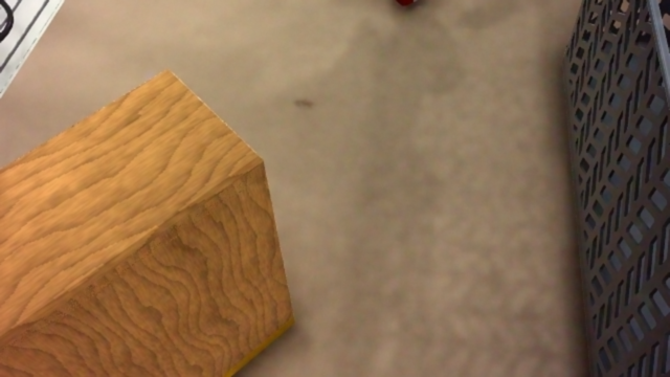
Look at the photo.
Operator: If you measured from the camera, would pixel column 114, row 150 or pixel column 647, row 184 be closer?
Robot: Pixel column 114, row 150 is closer to the camera.
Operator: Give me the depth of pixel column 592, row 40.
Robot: Pixel column 592, row 40 sits about 33.4 cm away.
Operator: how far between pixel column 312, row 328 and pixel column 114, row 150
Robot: 15.1 cm
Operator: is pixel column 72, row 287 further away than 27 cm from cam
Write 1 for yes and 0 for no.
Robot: 0
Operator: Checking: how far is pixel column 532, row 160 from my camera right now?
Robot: Looks like 36.1 cm.
